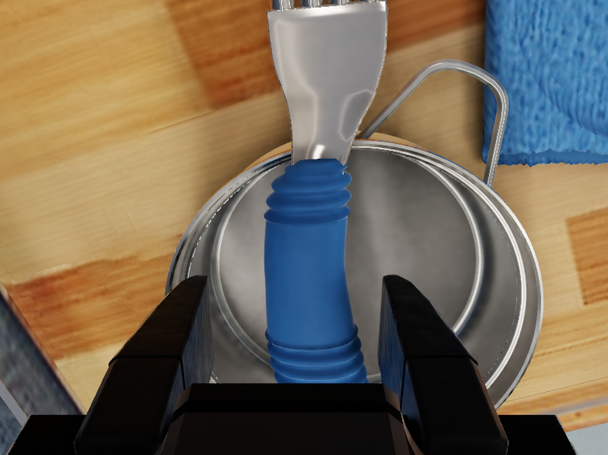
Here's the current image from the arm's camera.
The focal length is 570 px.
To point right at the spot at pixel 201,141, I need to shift 28 mm to the left and 35 mm up.
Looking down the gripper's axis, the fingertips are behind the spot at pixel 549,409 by 32 mm.
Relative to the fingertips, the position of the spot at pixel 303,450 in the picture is lower.
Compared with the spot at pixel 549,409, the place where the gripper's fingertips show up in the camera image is higher.
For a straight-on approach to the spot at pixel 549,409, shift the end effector 87 mm to the right and 59 mm down.
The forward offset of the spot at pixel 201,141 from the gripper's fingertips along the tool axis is 42 mm.
